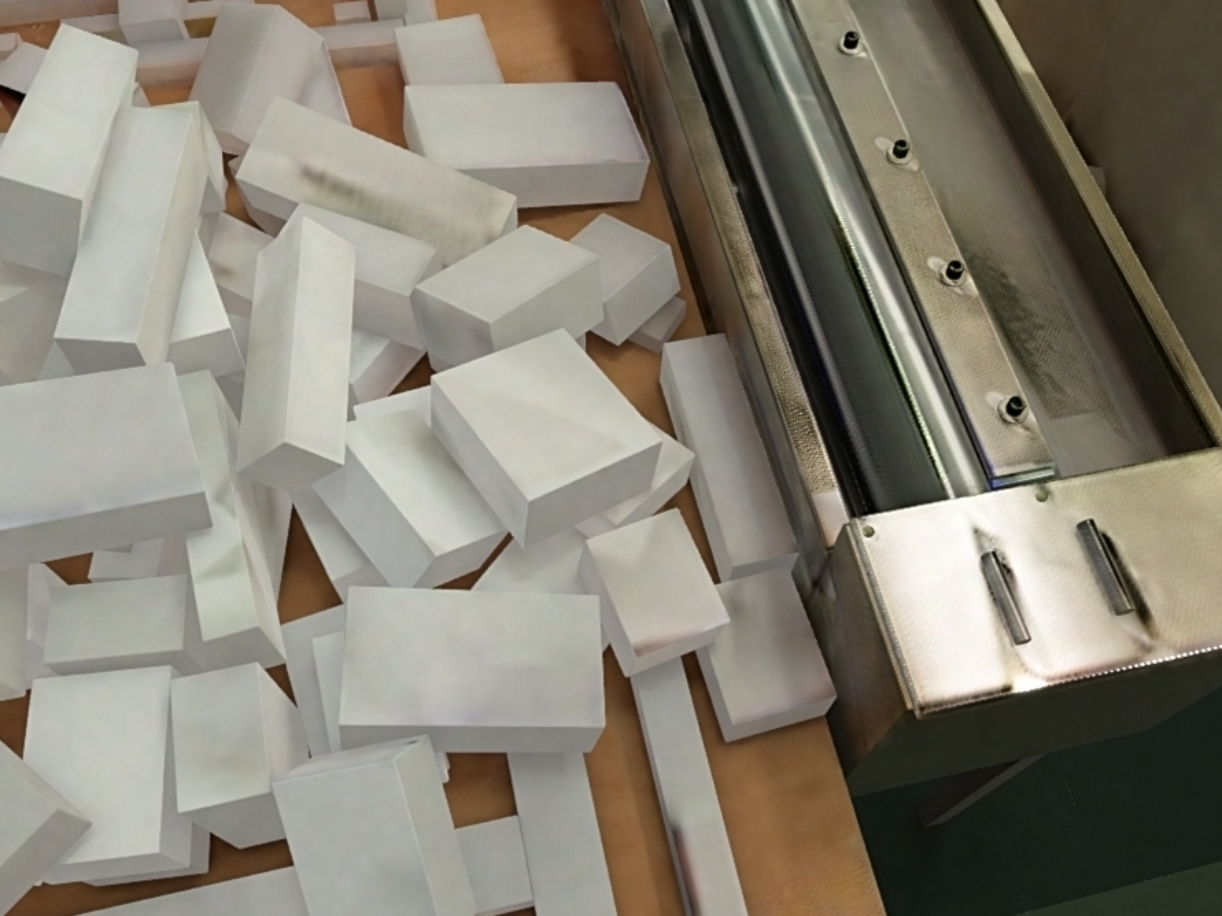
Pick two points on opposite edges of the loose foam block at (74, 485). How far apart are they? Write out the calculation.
Actual span ≈ 10.1 cm
Edge pixels: (52, 378), (88, 552)
Apparent span = sqrt((88 - 52)^2 + (552 - 378)^2) = 178 px
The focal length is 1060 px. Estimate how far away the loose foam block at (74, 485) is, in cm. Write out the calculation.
Distance from the camera = focal length * actual span / apparent span = 1060 * 10.1 / 178 = 60.1 cm
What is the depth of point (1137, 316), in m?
0.81
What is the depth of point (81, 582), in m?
0.78
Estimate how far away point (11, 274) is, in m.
0.66
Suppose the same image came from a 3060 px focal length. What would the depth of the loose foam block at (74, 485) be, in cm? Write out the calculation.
Distance from the camera = focal length * actual span / apparent span = 3060 * 10.1 / 178 = 173.6 cm
